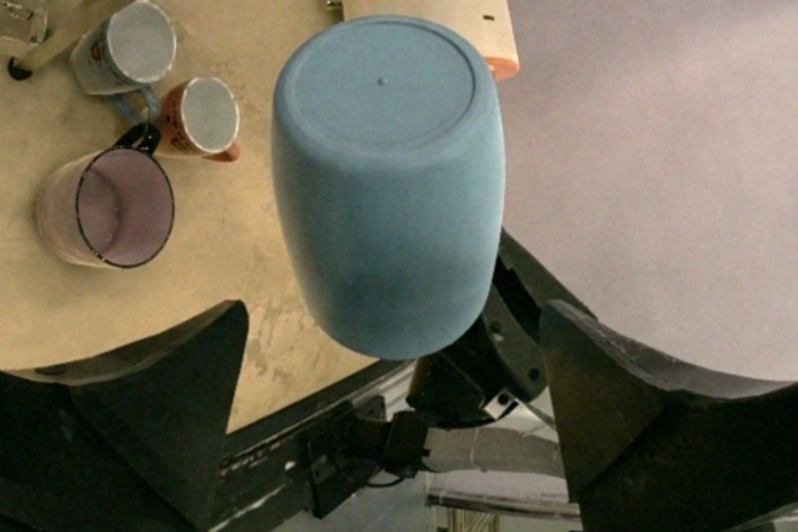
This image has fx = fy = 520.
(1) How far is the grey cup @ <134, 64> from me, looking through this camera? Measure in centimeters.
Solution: 39.5 centimeters
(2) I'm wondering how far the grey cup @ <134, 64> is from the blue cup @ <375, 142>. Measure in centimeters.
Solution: 39.2 centimeters
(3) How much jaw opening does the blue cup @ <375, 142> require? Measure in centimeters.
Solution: 6.0 centimeters
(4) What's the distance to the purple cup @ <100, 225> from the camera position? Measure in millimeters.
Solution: 388 millimeters
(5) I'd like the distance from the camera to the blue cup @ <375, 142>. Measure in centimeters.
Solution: 10.9 centimeters
